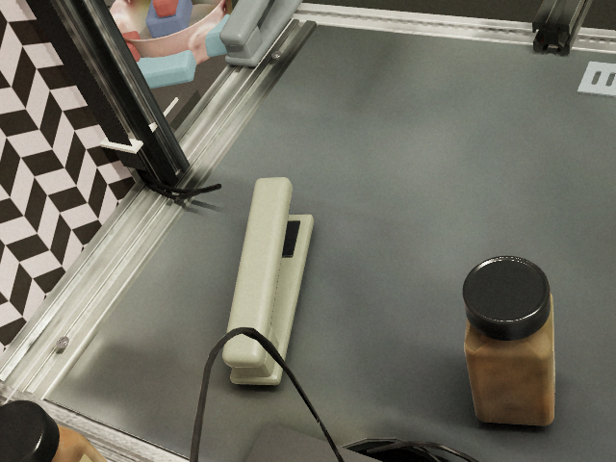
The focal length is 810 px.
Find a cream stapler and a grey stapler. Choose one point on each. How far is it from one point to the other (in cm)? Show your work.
Cream stapler: at (271, 285), depth ~ 52.3 cm
Grey stapler: at (249, 22), depth ~ 74.0 cm
Difference in the image plane ~ 22.8 cm
Depth difference = 74.0 - 52.3 = 21.7 cm
Straight-line distance = sqrt(difference in the image plane**2 + depth difference**2) = sqrt(22.8**2 + 21.7**2) = 31.5 cm
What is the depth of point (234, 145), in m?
0.70
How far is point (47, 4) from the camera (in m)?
0.54
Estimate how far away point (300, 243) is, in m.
0.59
